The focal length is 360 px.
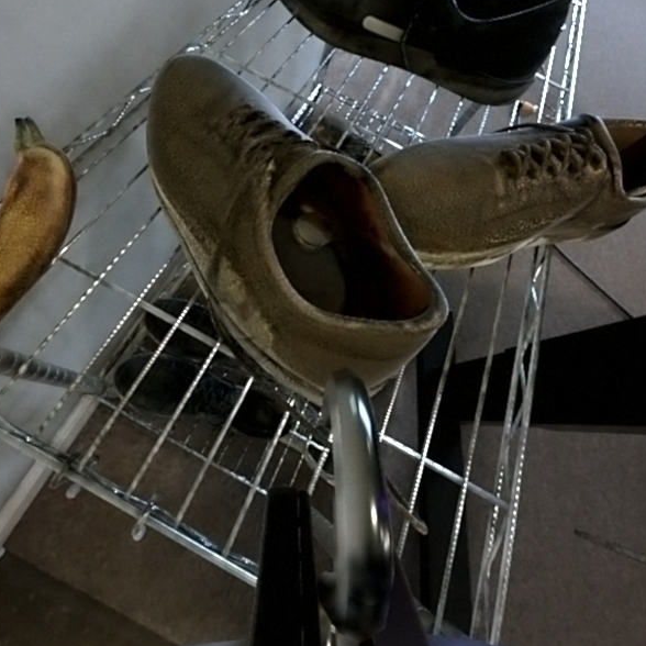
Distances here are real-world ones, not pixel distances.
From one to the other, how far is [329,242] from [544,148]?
0.523ft

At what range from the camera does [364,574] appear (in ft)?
0.086

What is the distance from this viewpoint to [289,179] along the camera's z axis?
6.56 inches

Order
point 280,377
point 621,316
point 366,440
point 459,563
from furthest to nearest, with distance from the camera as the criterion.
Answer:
point 621,316 > point 459,563 > point 280,377 > point 366,440

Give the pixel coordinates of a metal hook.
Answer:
(346, 598)

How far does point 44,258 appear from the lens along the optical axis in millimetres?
180

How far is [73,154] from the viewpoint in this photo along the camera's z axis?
0.941ft

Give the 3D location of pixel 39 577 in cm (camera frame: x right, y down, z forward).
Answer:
(-46.5, 37.4, 67.5)

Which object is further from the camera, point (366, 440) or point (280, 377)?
point (280, 377)

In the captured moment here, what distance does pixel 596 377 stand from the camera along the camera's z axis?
443mm

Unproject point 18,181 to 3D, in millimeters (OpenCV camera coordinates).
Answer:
(-168, -81, 169)

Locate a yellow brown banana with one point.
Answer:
[26,235]

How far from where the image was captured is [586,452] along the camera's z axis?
989 mm

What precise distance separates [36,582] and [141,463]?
206 mm

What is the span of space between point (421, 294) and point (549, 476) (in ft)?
3.049

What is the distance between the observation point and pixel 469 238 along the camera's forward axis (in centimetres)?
25.0

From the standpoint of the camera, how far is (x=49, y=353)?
0.463 metres

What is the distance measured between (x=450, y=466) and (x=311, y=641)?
2.544 ft

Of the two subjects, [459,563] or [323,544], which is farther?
[459,563]

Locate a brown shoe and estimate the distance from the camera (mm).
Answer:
(249,190), 177 mm
